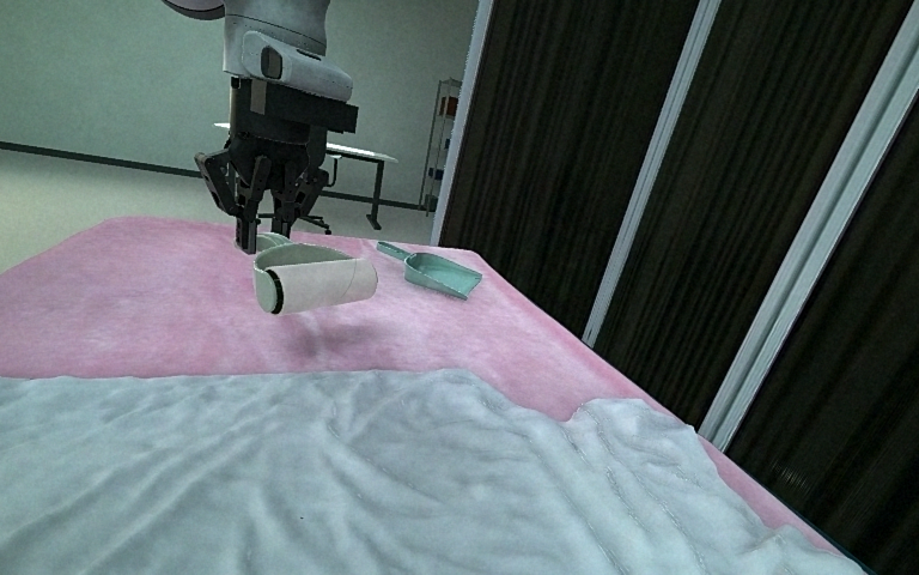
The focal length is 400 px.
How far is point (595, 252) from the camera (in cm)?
113.3
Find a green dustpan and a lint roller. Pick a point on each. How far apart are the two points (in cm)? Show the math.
Green dustpan: at (451, 277), depth ≈ 75.5 cm
Lint roller: at (321, 283), depth ≈ 36.4 cm
Gap across the image ≈ 11.2 cm
Depth gap = 75.5 - 36.4 = 39.1 cm
Distance = √(gap across the image² + depth gap²) = √(11.2² + 39.1²) = 40.7 cm
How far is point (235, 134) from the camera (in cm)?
38.3
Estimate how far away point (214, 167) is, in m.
0.375
